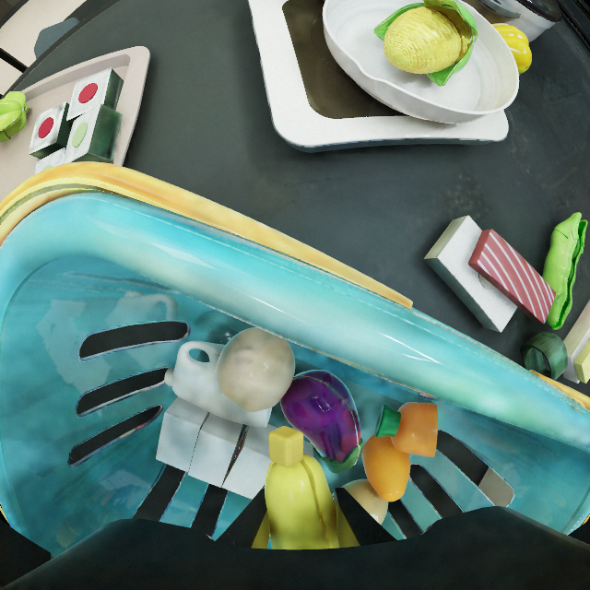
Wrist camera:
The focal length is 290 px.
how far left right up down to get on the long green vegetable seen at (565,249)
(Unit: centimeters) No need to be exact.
20 cm right / 12 cm up

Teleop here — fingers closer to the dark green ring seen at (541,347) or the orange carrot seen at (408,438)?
The orange carrot

